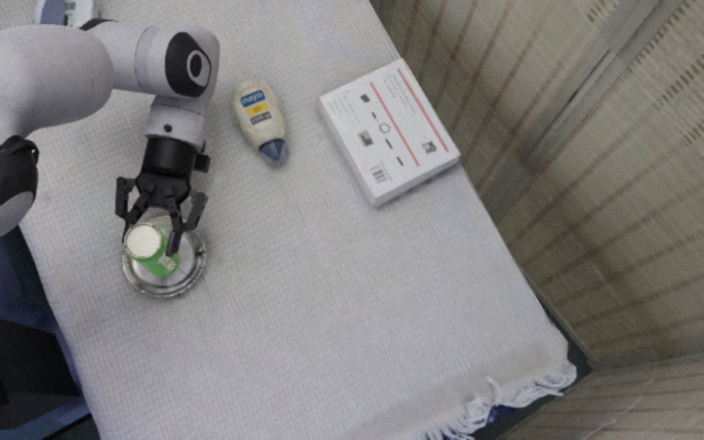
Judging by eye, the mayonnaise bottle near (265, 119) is 4 ft from the camera.
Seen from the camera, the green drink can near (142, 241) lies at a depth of 4 ft.
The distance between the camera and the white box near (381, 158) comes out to 4 ft.
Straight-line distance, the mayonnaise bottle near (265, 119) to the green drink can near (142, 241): 1 ft.
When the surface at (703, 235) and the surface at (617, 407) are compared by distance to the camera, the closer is the surface at (703, 235).
